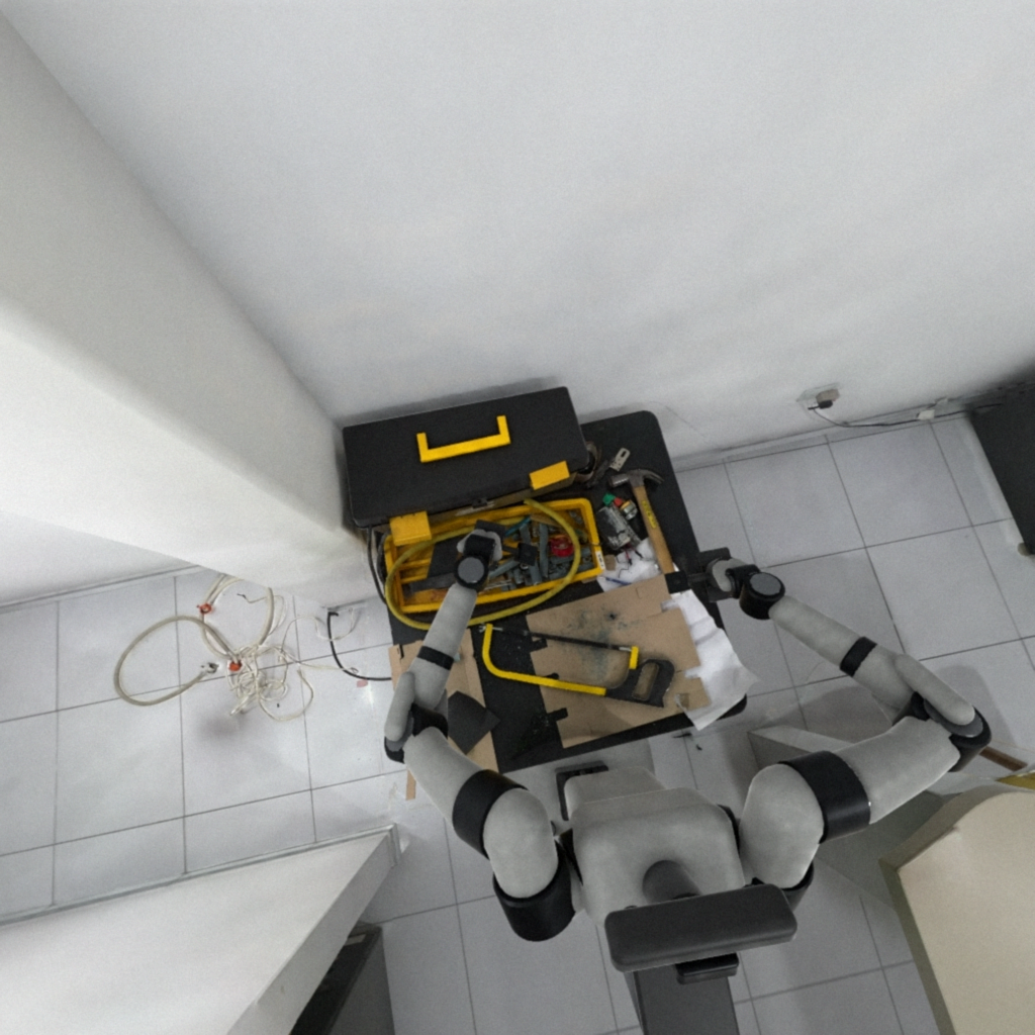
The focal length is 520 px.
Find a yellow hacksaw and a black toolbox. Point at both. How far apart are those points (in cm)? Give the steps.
Yellow hacksaw: pixel (634, 669), depth ~ 118.6 cm
Black toolbox: pixel (402, 491), depth ~ 106.4 cm
Offset across the image ~ 63.7 cm
Depth offset = 118.6 - 106.4 = 12.2 cm
Distance = sqrt(offset across the image**2 + depth offset**2) = sqrt(63.7**2 + 12.2**2) = 64.9 cm
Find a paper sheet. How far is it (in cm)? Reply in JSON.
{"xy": [721, 668], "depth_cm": 120.5}
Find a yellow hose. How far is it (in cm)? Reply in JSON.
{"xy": [563, 581], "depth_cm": 120.2}
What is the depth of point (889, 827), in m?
1.160
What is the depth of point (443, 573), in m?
1.239
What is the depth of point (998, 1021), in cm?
85.1
